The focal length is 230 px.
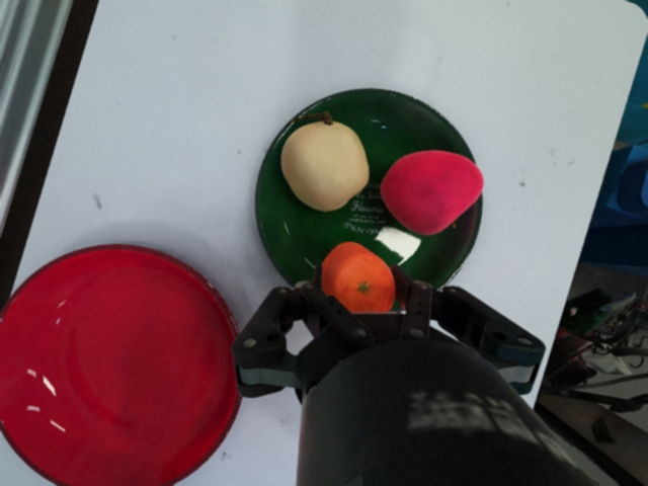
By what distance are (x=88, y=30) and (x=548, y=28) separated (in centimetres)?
70.1

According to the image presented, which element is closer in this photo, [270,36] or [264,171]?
[264,171]

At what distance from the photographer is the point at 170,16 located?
0.261m

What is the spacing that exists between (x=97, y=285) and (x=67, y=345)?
0.250ft

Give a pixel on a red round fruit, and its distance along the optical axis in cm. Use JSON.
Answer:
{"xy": [435, 177], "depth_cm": 18.0}

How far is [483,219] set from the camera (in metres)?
0.265

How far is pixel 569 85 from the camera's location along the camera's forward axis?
0.265 meters

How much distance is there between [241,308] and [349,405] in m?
0.228

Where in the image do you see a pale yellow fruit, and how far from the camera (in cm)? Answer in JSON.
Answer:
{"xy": [320, 153], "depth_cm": 19.8}

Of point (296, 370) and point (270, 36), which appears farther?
point (270, 36)

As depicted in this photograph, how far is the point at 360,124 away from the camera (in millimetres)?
256

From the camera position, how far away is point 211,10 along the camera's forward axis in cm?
26.1

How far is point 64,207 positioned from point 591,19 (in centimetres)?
62.9

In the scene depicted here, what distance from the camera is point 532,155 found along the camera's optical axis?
26.5 cm

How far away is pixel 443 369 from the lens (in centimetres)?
6.2

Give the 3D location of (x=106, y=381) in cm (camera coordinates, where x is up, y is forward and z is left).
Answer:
(-15.2, 25.8, 23.9)

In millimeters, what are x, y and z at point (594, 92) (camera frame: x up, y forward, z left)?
(170, 266, -307)

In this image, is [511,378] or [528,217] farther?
[528,217]

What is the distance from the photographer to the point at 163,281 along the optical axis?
0.261 metres
